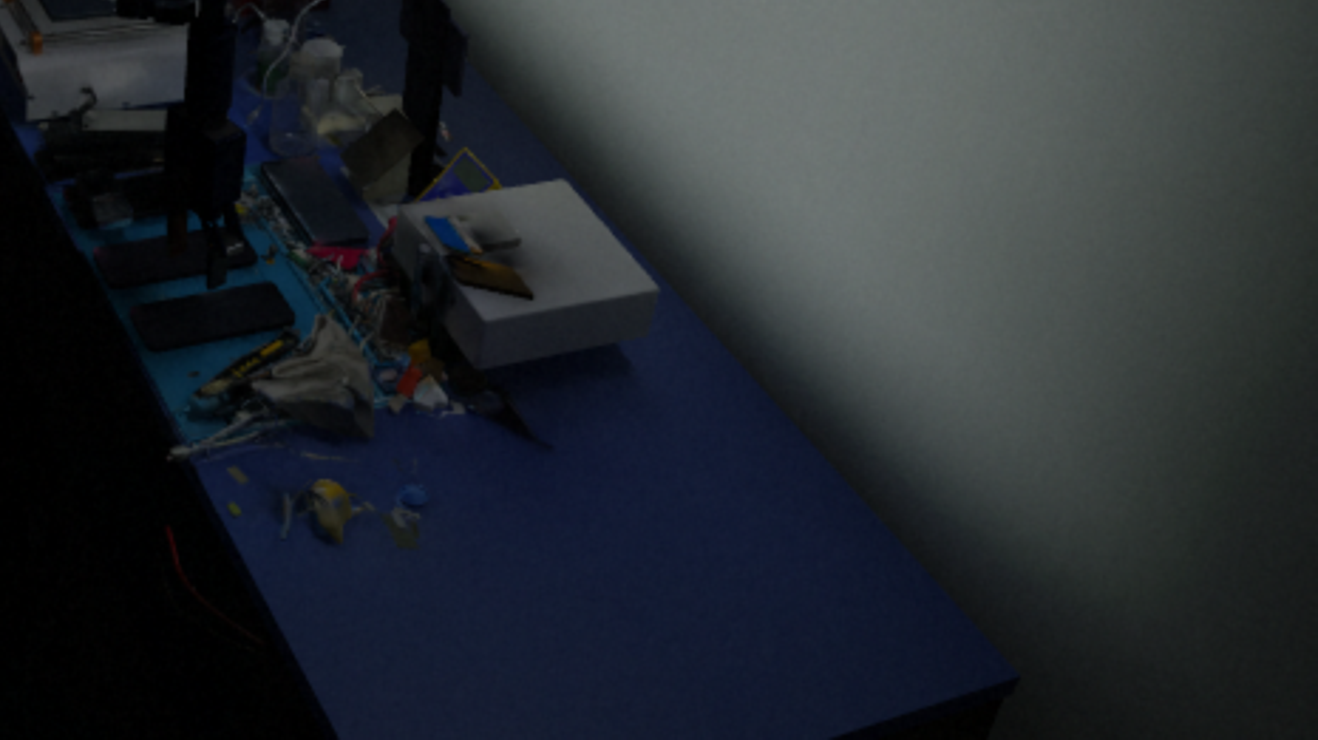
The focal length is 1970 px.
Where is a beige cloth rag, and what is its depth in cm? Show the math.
Location: (347, 401)
Edges: (294, 354), (373, 427)
Span in pixels = sqrt((373 - 294)^2 + (427 - 354)^2) = 108 px
Actual span ≈ 11.4 cm
Depth = focal length * actual span / span in pixels = 1970 * 11.4 / 108 = 207.9 cm
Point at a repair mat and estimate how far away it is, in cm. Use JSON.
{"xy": [216, 352], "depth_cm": 204.5}
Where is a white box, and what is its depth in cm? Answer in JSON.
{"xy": [582, 313], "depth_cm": 201.6}
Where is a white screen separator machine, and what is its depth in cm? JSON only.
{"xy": [140, 52], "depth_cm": 236.4}
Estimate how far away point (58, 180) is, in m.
2.25
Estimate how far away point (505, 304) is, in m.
1.99
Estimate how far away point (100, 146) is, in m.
2.30
